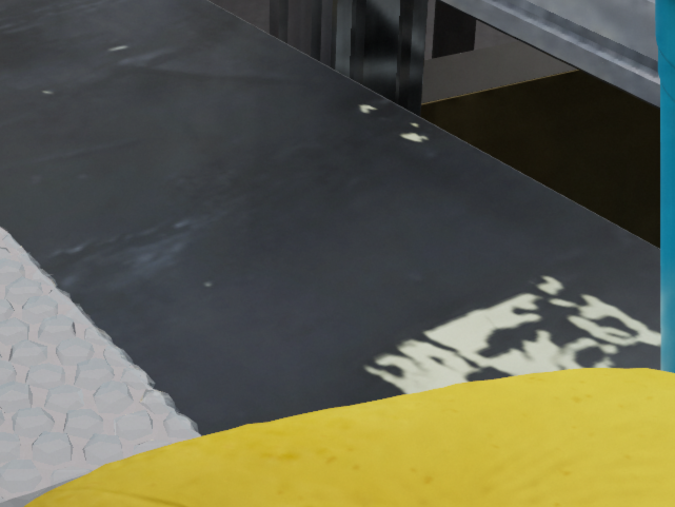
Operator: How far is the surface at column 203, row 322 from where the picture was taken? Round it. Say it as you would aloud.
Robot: Forty-three centimetres
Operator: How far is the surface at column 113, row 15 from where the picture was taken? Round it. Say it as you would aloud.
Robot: Sixty-three centimetres
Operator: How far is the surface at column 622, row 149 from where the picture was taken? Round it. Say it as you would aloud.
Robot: Eighty-eight centimetres
